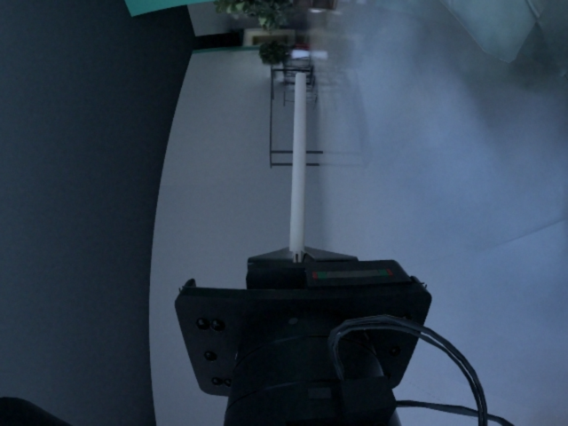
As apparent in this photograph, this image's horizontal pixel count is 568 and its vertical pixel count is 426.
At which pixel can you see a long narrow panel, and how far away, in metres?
(300, 228), 0.152 metres

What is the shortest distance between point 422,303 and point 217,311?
8.0cm

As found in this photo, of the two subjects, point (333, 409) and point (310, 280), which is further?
point (310, 280)

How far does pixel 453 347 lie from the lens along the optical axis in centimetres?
4.9

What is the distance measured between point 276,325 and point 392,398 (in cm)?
4.7

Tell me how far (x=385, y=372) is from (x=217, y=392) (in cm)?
8.3

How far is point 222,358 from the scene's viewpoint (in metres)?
0.10

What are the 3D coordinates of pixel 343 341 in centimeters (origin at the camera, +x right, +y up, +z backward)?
(1.9, -4.1, -7.6)

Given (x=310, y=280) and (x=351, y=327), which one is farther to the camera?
(x=310, y=280)

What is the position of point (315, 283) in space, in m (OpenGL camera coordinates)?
(0.012, -0.027, -0.097)

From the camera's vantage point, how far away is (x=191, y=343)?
0.10 metres

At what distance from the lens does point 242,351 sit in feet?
0.28

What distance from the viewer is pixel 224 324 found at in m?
0.09

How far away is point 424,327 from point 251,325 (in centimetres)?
6.3

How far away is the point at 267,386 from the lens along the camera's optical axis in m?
0.06

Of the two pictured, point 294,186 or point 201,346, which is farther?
point 294,186

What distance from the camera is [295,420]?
1.89 inches

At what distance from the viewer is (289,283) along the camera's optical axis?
0.364 ft
